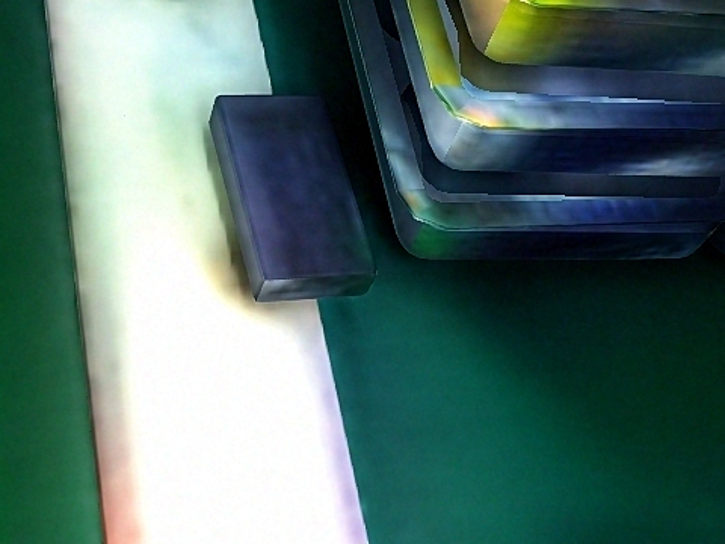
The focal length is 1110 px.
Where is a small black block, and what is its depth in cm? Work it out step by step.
Location: (280, 242)
Opposite edges: (267, 95), (319, 299)
Span in pixels = √((319 − 267)² + (299 − 95)²) = 211 px
Physical span ≈ 4.6 cm
Distance from the camera = focal length × physical span ÷ span in pixels = 1110 × 4.6 ÷ 211 = 24.2 cm
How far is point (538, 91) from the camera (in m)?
0.209
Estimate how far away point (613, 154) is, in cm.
22.1
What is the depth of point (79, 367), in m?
0.211
